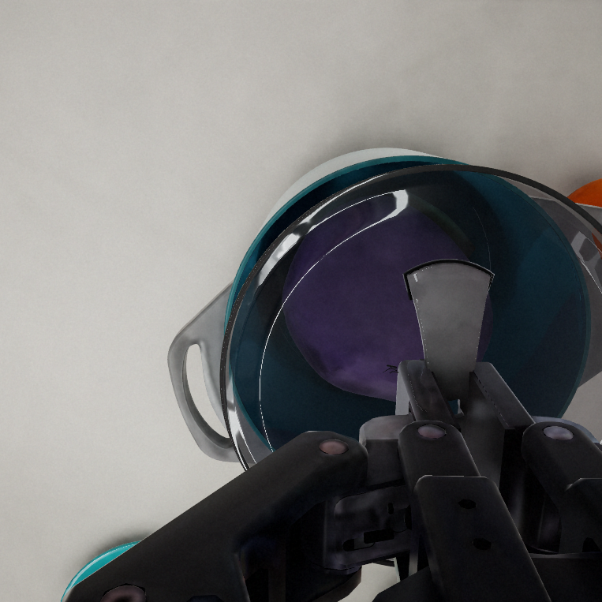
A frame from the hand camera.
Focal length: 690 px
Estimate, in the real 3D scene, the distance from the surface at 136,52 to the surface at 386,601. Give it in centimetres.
about 23.4 cm
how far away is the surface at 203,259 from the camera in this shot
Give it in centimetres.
about 29.1 cm
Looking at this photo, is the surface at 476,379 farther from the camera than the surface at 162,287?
no
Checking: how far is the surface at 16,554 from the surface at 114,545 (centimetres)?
about 4.8 cm
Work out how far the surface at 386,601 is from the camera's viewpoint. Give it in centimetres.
about 9.2 cm
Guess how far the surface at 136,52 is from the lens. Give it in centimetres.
about 26.7 cm
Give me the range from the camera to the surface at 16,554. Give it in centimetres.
about 33.2 cm
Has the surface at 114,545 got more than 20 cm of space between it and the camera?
yes
